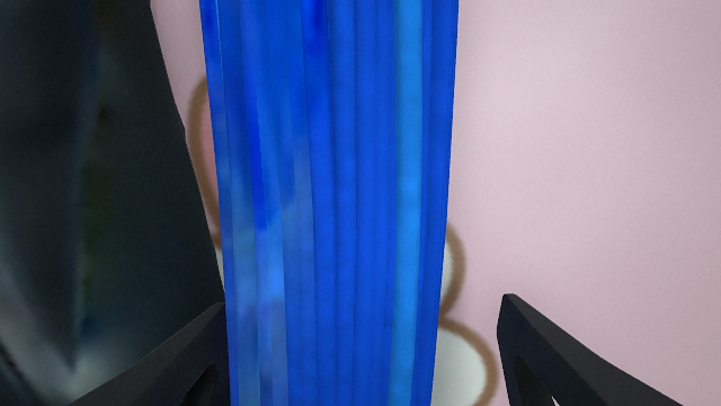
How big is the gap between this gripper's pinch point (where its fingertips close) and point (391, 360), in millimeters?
21

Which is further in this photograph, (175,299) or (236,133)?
(175,299)

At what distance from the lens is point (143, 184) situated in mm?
105

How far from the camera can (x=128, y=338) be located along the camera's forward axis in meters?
0.107

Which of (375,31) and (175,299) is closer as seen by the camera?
(375,31)

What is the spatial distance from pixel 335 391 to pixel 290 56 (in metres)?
0.070

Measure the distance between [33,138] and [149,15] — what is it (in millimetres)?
43

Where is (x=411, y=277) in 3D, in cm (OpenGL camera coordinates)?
(1.1, -1.6, -9.2)

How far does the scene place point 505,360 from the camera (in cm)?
10.9

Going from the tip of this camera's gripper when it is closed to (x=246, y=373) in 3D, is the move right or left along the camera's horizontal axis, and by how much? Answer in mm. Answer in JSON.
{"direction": "left", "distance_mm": 26}

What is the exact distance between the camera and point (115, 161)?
10.0 centimetres

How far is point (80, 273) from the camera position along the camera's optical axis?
0.100 meters

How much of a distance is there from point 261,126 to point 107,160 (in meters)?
0.041

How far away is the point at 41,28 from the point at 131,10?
0.84 inches

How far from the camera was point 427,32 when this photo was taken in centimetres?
8.8

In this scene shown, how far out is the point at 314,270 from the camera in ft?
0.296

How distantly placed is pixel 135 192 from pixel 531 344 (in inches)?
3.73

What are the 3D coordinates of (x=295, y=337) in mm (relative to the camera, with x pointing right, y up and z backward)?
(-14, -28, -93)

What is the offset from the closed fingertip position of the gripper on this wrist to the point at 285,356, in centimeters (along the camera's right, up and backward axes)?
(-1.7, -0.3, 2.2)

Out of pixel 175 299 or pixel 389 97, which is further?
pixel 175 299

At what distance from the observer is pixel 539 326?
0.298ft

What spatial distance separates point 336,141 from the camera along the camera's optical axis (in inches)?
3.43

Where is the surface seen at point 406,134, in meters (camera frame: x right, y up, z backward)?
(0.009, 0.013, -0.086)
